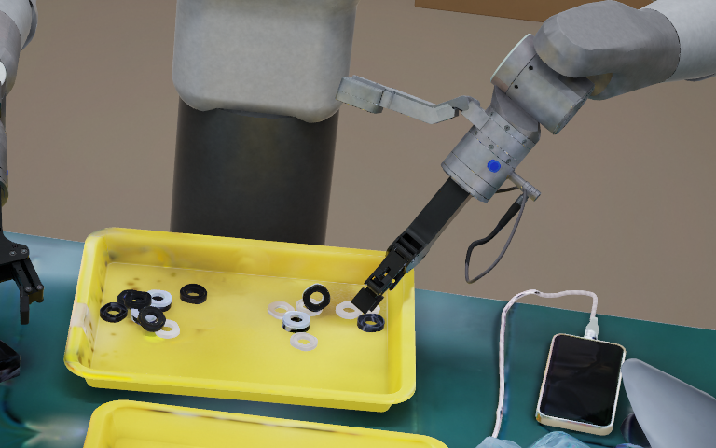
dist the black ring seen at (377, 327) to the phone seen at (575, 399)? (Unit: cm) It comes to 22 centimetres.
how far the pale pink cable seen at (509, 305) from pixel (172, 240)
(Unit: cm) Close to 35 centimetres.
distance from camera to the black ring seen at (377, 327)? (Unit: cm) Depth: 259 centimetres.
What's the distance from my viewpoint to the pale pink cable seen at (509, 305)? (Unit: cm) Roughly 265 centimetres.
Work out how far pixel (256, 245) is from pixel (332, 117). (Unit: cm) Somewhere around 17 centimetres.
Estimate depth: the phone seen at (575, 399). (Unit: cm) It's roughly 251 centimetres from the lens.
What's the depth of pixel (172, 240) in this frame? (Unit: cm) Its depth is about 265 centimetres.
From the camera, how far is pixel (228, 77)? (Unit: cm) Around 265 centimetres.
